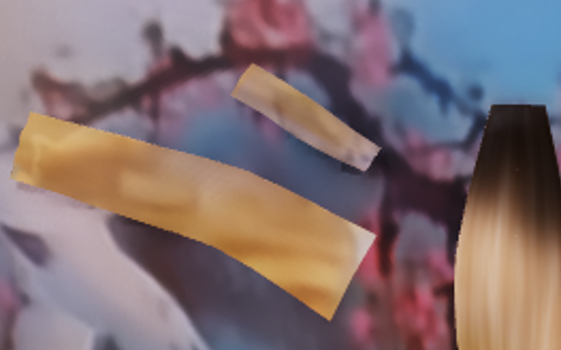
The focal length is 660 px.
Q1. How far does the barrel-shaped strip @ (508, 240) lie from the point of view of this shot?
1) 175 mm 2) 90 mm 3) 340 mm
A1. 1

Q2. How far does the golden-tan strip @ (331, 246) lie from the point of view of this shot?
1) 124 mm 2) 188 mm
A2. 2

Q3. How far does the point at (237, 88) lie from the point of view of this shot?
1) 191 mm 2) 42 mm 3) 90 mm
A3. 1

